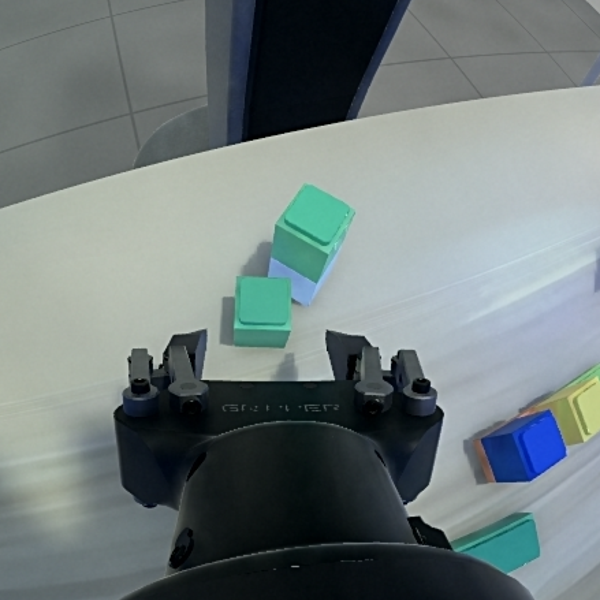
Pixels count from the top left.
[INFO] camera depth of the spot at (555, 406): 0.258 m
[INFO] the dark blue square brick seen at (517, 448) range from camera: 0.231 m
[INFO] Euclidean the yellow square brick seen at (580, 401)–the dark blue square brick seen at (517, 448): 0.053 m
